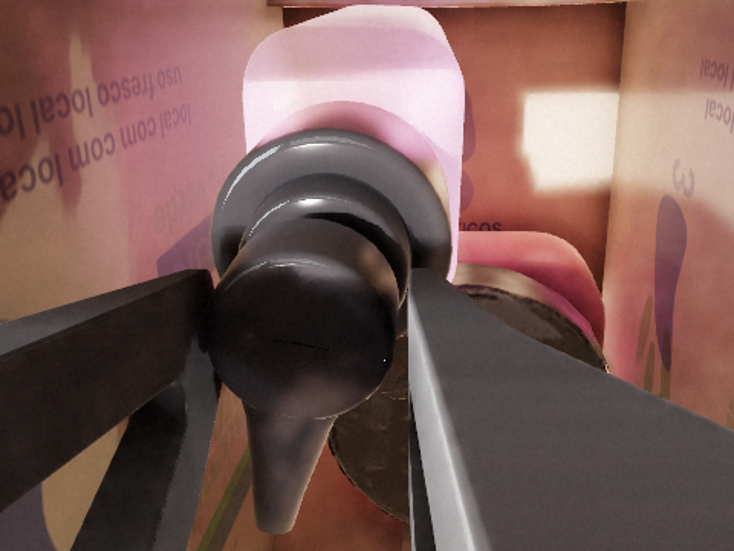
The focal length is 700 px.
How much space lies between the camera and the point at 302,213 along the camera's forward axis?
0.296 feet

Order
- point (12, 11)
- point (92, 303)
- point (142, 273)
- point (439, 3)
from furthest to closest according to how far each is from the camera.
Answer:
point (439, 3) > point (142, 273) > point (12, 11) > point (92, 303)

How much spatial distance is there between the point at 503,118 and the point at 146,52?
14.3 cm

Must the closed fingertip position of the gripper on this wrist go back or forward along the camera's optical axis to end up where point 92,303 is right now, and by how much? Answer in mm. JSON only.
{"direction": "back", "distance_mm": 25}

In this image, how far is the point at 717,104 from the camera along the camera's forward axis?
5.84 inches

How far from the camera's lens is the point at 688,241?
0.17 m

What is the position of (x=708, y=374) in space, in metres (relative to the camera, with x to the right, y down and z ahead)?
(0.076, 0.022, 0.151)

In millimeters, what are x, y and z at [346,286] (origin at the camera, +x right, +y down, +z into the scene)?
(-2, 1, 73)

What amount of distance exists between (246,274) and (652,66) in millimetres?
167

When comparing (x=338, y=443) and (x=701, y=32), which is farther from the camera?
(x=338, y=443)

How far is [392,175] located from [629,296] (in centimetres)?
15.1

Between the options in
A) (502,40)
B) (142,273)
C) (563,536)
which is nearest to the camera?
(563,536)

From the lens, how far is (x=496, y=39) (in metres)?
0.23

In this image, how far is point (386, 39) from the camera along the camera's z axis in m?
0.12

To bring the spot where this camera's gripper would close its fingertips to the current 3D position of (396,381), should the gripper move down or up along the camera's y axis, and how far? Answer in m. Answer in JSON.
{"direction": "down", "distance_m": 0.028}

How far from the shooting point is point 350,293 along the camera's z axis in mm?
73

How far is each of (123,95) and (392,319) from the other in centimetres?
7.5

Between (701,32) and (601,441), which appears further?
(701,32)

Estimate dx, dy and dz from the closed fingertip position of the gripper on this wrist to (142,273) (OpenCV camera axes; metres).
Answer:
(-0.035, -0.005, 0.047)

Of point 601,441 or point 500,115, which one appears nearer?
point 601,441

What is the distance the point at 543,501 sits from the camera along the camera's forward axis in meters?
0.02

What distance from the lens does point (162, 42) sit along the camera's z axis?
14.1 cm

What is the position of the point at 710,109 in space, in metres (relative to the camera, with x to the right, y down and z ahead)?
(0.077, -0.037, 0.153)

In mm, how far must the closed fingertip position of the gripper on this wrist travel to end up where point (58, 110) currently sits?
50

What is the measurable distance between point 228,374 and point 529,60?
7.57 inches

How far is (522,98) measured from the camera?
24.1cm

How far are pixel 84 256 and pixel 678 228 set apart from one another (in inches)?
5.41
